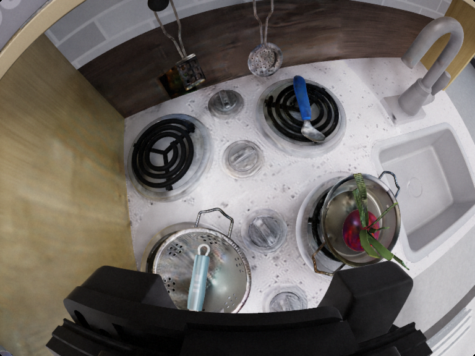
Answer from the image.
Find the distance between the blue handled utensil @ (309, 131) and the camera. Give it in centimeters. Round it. 24 cm.
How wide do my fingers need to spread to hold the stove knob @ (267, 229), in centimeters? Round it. 4 cm.
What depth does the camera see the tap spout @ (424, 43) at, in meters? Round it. 0.11 m.
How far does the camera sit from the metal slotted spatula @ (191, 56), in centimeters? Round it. 20 cm.
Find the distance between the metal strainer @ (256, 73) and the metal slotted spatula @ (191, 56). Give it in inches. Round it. 3 in.
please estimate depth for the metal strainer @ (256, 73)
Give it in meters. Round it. 0.23 m.
